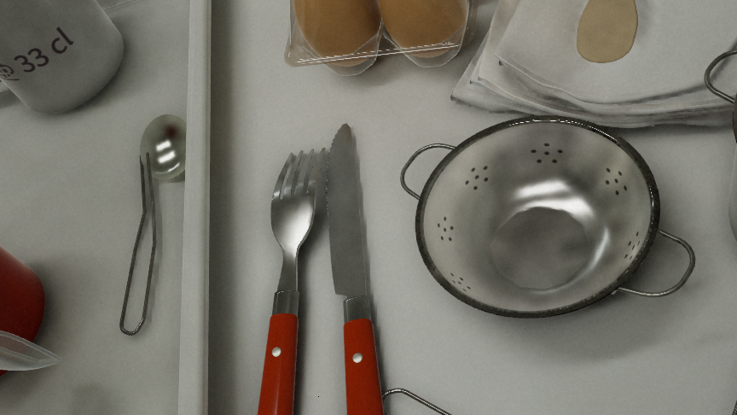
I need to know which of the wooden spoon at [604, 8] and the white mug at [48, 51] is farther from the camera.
The white mug is the more distant one.

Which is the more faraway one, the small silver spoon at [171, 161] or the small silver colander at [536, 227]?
The small silver spoon, by depth.

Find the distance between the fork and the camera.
It's about 35.9 centimeters away.

